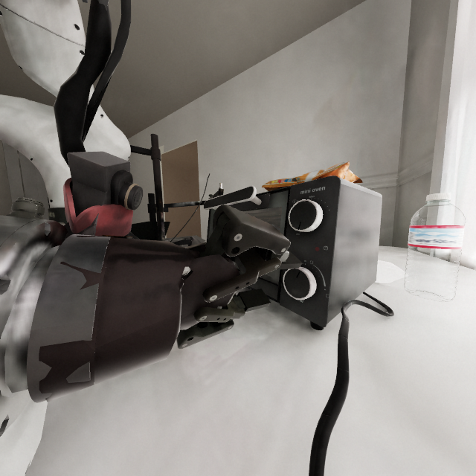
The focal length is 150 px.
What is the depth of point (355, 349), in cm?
17.4
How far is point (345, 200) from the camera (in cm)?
18.9
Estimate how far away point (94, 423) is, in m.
0.114
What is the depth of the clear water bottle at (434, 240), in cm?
27.1
